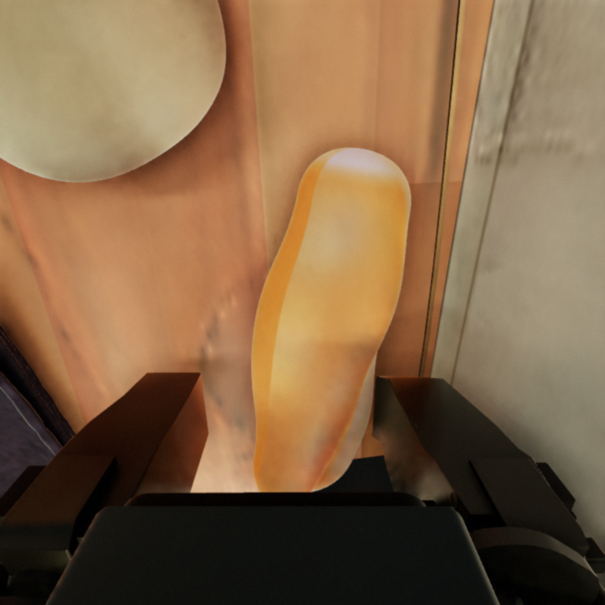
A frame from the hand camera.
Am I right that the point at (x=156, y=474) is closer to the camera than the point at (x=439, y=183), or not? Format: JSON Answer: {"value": true}
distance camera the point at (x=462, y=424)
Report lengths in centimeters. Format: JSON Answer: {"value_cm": 7.4}
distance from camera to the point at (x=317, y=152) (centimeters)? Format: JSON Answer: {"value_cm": 9.2}
